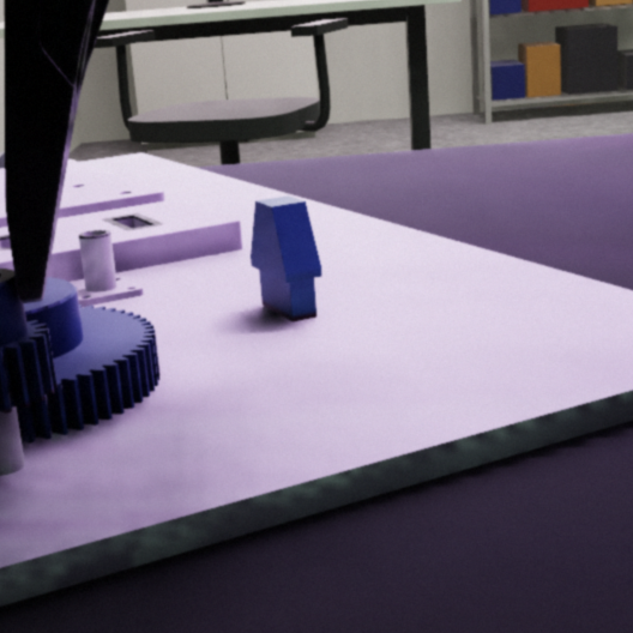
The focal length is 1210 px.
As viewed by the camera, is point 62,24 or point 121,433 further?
point 121,433

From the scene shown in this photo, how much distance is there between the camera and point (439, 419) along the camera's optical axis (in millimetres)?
217

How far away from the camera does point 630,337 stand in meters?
0.254

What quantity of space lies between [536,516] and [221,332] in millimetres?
107

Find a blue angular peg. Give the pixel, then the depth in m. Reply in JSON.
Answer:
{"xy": [297, 267], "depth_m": 0.278}

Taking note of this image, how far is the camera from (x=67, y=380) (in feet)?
0.728

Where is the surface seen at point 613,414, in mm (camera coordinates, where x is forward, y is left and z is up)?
(223, -54, -18)

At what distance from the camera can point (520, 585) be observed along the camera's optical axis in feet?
0.562

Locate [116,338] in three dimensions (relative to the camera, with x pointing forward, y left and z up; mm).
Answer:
(245, 40, -4)

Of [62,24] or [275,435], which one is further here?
[275,435]

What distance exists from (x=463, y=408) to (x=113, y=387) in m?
0.066

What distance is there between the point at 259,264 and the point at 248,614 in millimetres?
134

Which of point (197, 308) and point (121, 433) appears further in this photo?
point (197, 308)

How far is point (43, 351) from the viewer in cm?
20.2

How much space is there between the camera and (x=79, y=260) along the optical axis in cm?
33.7

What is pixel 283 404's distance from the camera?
23.0 centimetres

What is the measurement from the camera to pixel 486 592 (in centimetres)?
17.0

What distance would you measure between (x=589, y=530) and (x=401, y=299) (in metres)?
0.117
